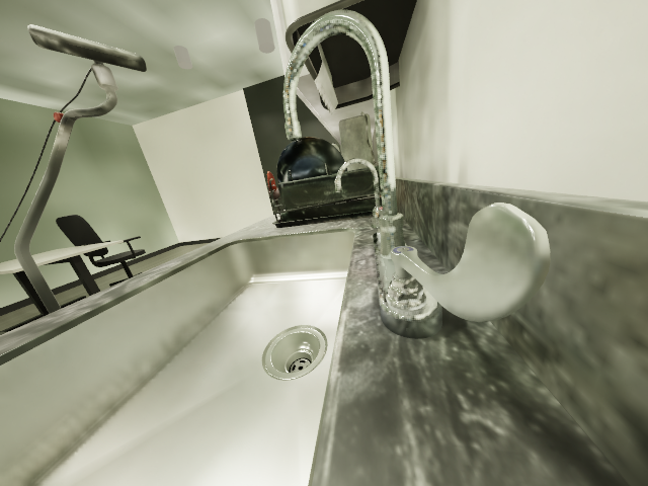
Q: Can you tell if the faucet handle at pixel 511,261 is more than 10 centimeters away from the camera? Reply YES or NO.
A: NO
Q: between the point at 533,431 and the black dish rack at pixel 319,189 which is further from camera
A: The black dish rack at pixel 319,189
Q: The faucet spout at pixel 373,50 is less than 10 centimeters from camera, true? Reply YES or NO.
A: NO
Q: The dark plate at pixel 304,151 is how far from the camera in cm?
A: Approx. 58.6 centimeters
